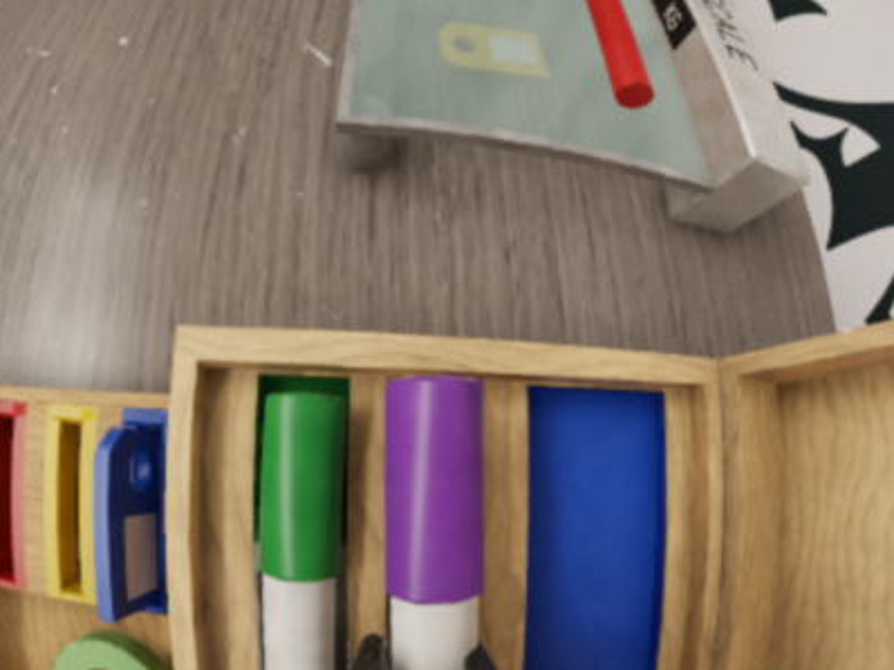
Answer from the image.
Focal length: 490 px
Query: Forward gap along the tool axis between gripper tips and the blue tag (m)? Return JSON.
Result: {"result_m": 0.033}
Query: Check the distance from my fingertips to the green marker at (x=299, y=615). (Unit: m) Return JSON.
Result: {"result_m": 0.029}
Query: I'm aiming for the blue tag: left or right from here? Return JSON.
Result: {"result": "left"}
